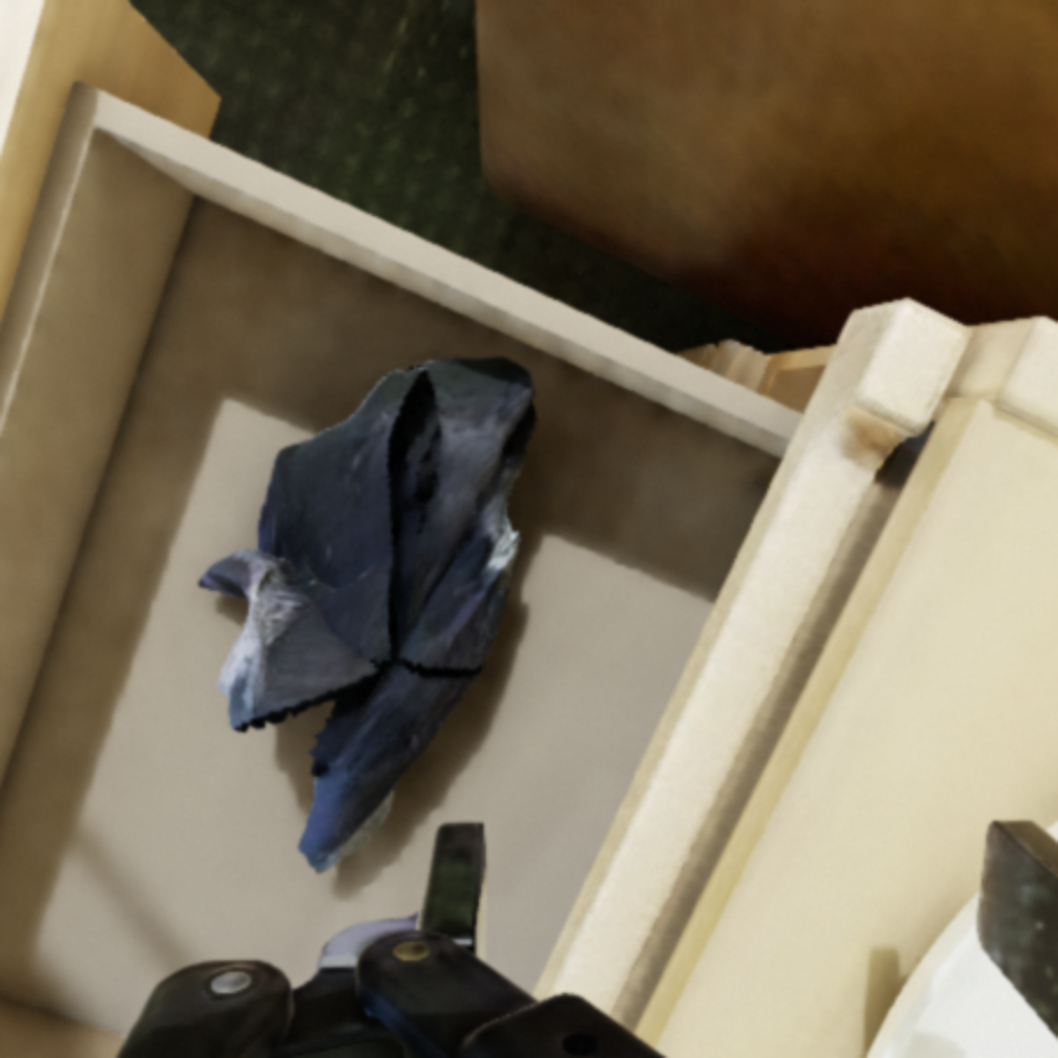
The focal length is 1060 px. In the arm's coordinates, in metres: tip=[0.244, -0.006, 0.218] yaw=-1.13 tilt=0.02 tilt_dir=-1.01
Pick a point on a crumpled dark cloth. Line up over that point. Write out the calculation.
Crumpled dark cloth: pixel (349, 575)
Where the gripper would land: (598, 597)
Offset right in the image ~ -0.085 m
Offset up in the image ~ 0.017 m
Image right, in the arm's axes = (cos(yaw), sin(yaw)) = (cos(-1.13), sin(-1.13)) = (0.427, -0.904)
Image up, in the arm's axes = (-sin(yaw), cos(yaw)) = (0.904, 0.427)
Move = offset right * image right + offset up * image up = -0.085 * (0.427, -0.904) + 0.017 * (0.904, 0.427) = (-0.021, 0.084) m
New position = tip + move = (0.244, -0.006) + (-0.021, 0.084) = (0.223, 0.078) m
Distance to move = sqrt((-0.021)**2 + 0.084**2) = 0.087 m
Lined up before moving (within 0.02 m)? 0.087 >= 0.02, so no
